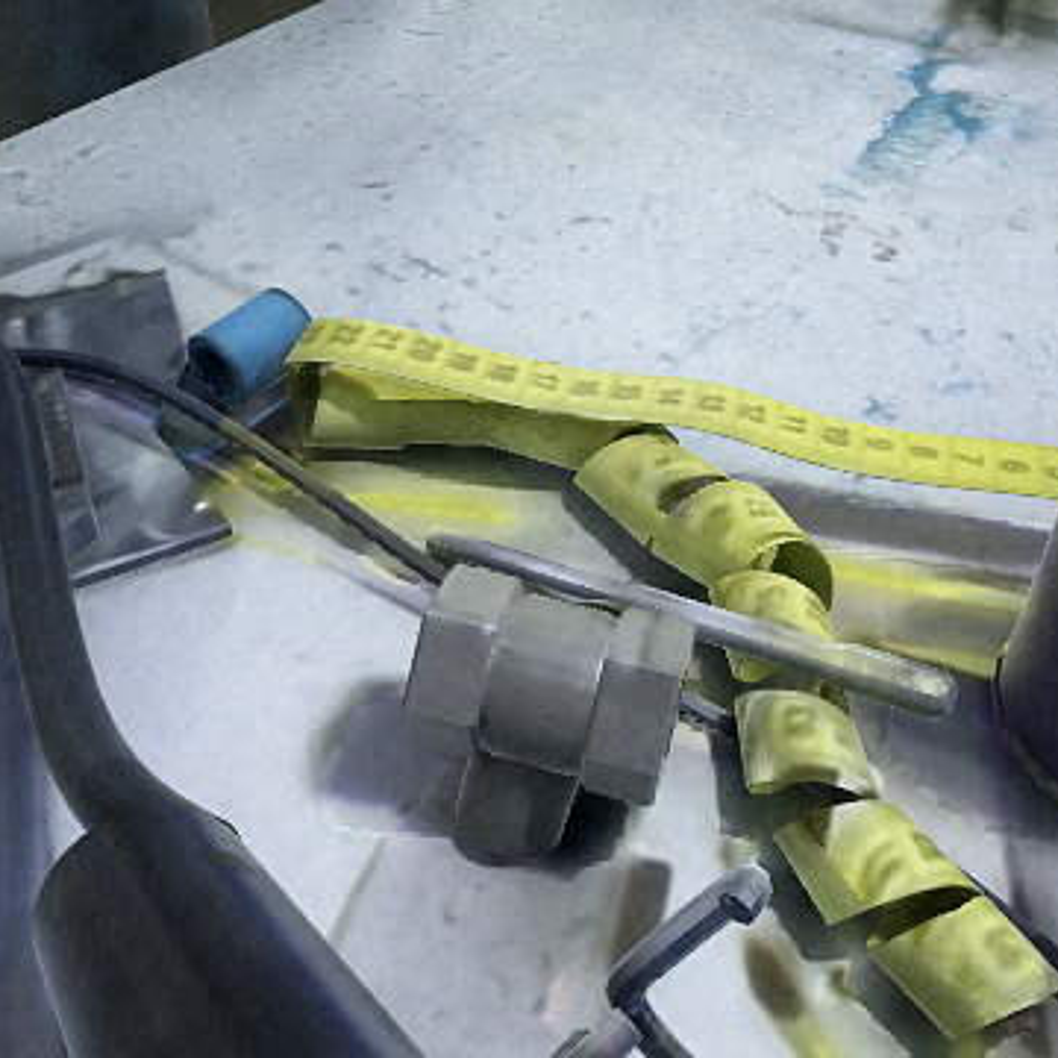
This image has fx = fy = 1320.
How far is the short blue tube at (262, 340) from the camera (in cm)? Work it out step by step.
True size ≈ 3.4 cm
Endpoints: (200, 382), (306, 311)
Size in pixels = √((306 - 200)² + (382 - 311)²) = 128 px
Depth = focal length · true size / size in pixels = 1320 · 3.4 / 128 = 35.1 cm
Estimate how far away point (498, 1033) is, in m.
0.233
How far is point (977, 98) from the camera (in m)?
0.476
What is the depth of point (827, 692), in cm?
28.1
